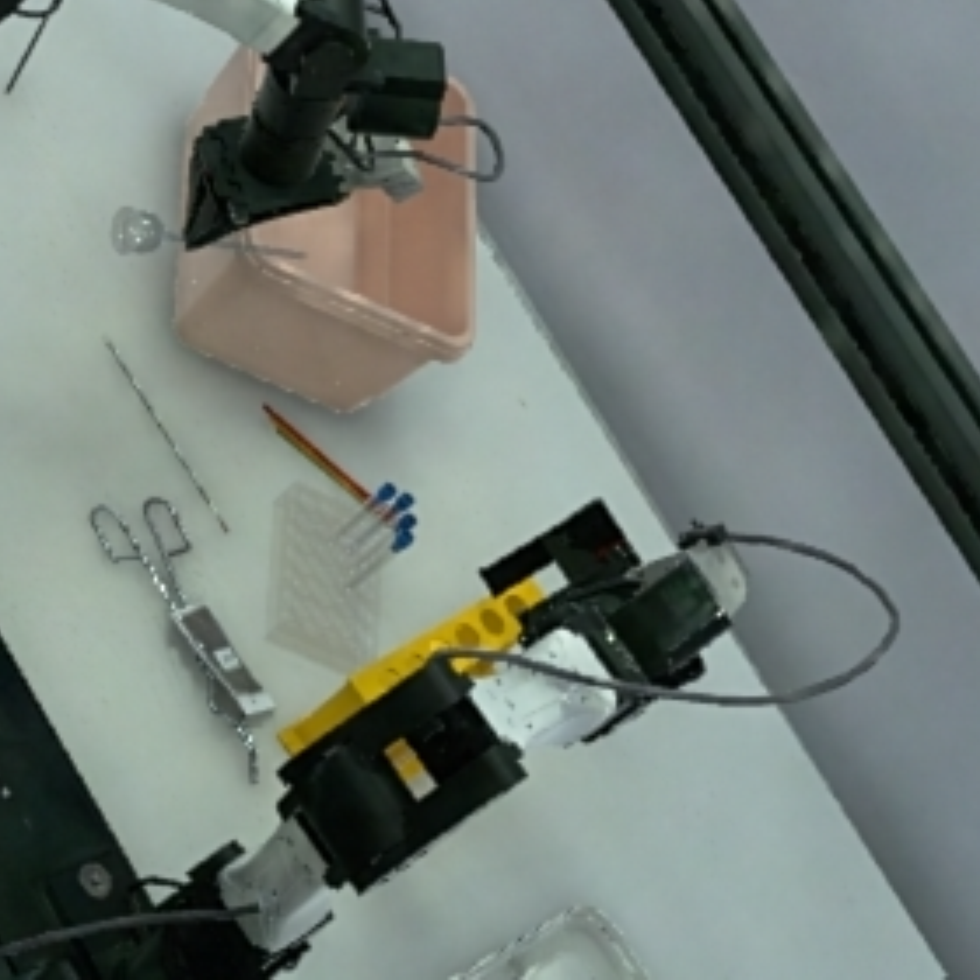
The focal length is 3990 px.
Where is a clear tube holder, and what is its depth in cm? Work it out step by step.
Location: (320, 631)
Endpoints: (270, 575), (381, 583)
Apparent size = sqrt((381 - 270)^2 + (583 - 575)^2) = 111 px
Actual size: about 8.9 cm
Distance from the camera = focal length * actual size / apparent size = 3990 * 8.9 / 111 = 319.9 cm
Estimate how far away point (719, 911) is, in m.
3.08
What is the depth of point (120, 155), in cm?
319.0
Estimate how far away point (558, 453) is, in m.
3.28
